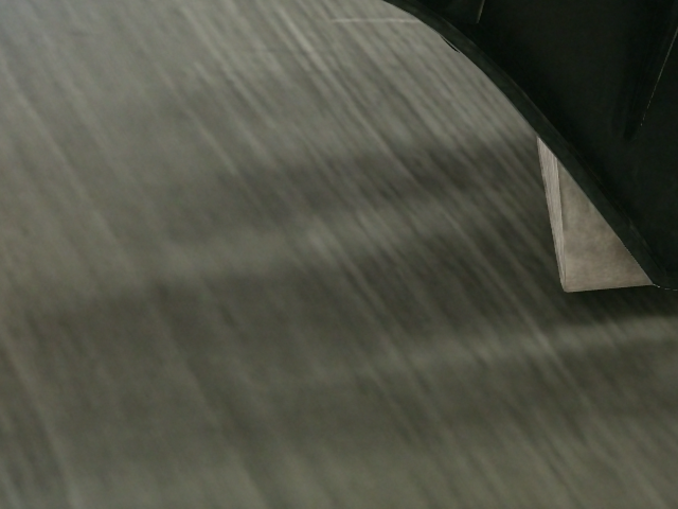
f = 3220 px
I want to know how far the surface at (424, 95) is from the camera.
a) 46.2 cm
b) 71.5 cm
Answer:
b)
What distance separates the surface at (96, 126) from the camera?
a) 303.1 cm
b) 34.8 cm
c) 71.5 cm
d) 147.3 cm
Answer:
c)
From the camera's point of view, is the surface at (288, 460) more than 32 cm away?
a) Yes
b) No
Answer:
a)
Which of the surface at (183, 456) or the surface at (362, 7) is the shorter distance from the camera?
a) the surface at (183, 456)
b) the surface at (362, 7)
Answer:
a)
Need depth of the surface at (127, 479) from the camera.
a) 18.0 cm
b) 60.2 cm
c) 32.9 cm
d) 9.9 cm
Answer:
b)
